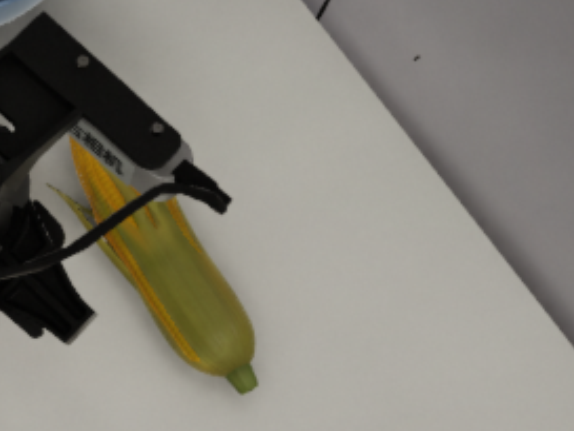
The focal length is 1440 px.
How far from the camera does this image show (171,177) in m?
0.616

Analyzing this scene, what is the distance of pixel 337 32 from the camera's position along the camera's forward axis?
978mm

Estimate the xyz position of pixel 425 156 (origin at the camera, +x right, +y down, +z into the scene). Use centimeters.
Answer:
(9.2, -3.9, 97.6)

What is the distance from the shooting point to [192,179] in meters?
0.617

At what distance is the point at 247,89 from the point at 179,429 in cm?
23.2

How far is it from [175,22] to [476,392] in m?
0.309

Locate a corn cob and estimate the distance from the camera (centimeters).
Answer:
(219, 343), 84.2 centimeters

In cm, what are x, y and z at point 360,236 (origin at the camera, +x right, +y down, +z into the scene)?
(4.7, 1.4, 93.3)

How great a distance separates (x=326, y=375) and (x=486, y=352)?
0.106 meters

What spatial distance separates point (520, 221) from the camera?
92.6cm

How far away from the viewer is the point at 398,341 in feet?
3.003

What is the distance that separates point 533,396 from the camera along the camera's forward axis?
3.033 feet

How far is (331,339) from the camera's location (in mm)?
905

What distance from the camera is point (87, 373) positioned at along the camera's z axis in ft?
2.826
